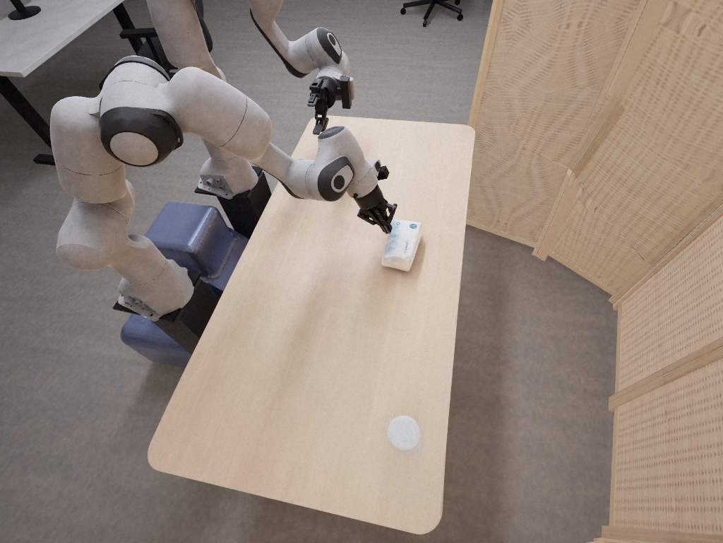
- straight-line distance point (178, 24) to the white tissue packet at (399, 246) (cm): 79
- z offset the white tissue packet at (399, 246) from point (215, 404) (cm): 15
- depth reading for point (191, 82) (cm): 60
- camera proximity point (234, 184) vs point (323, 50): point (323, 50)
